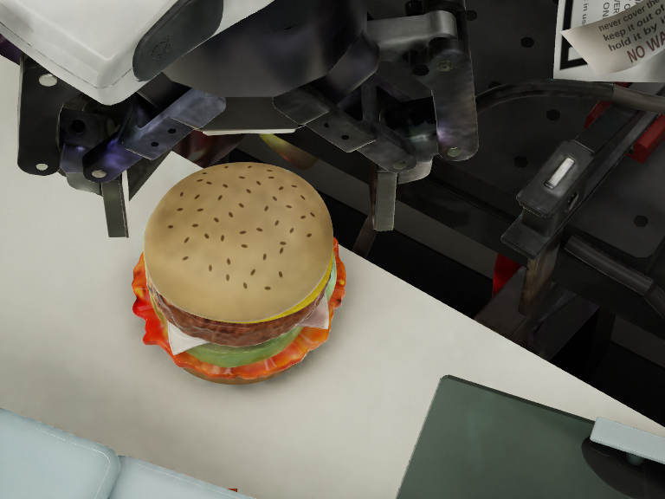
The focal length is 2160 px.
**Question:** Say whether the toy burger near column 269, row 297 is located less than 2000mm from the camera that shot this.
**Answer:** yes

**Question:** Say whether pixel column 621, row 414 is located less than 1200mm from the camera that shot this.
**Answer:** yes

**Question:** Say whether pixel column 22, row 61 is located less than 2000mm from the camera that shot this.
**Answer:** yes

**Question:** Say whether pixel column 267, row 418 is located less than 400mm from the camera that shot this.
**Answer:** no

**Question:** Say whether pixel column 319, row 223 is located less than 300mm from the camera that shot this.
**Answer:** no

